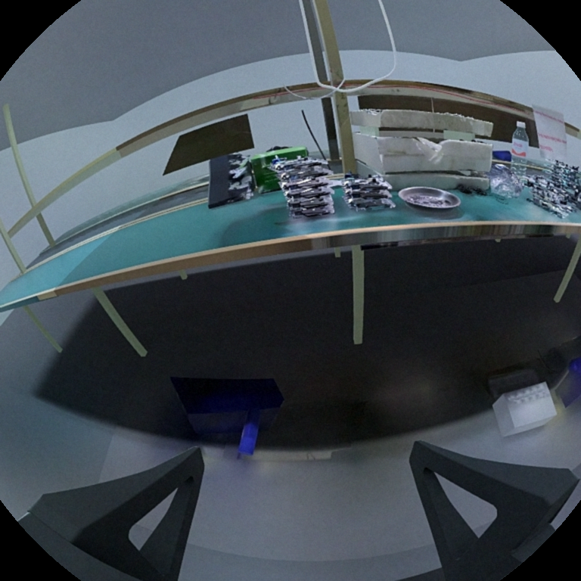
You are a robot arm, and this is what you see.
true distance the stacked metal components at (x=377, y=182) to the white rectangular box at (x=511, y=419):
92 cm
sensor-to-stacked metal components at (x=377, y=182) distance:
44 cm
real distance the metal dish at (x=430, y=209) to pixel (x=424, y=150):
20 cm
